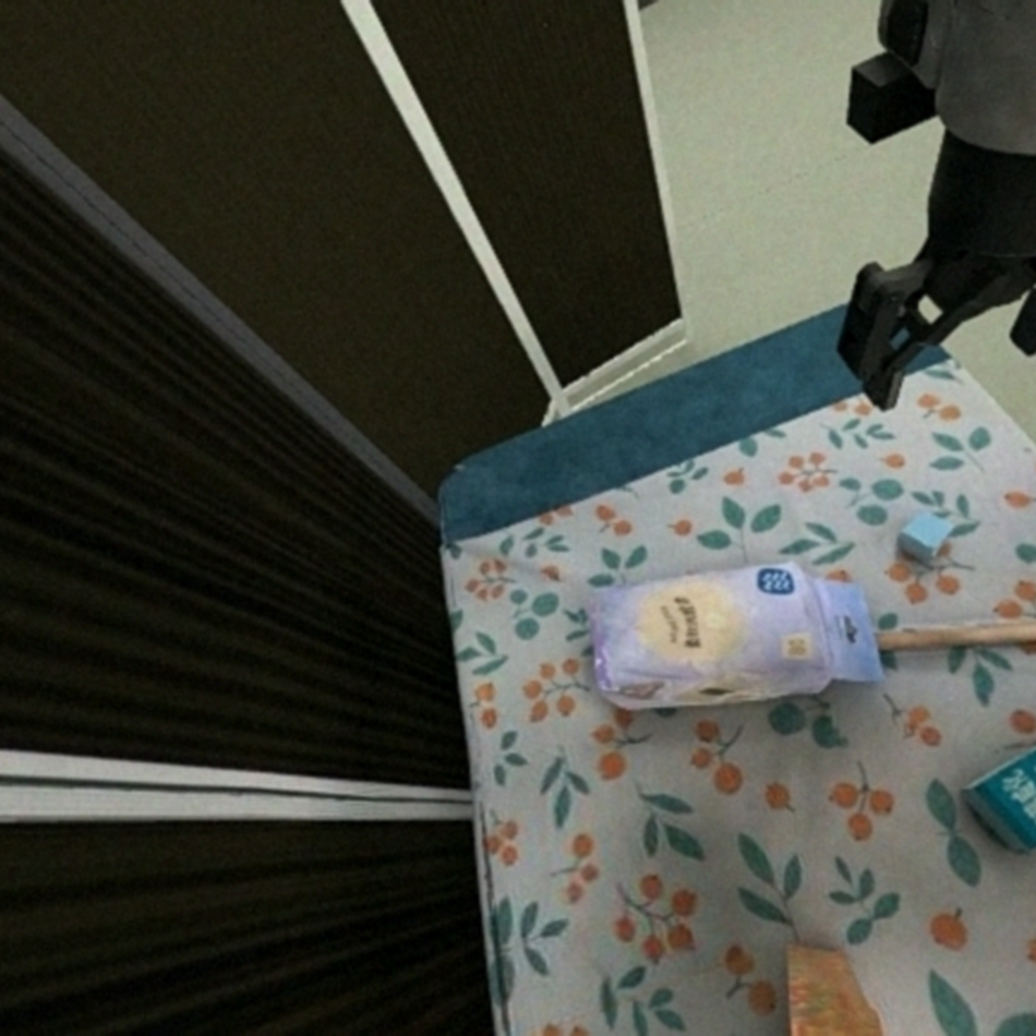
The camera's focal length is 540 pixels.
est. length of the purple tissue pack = 27.9 centimetres
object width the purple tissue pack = 12.6 centimetres
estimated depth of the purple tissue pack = 50.5 centimetres
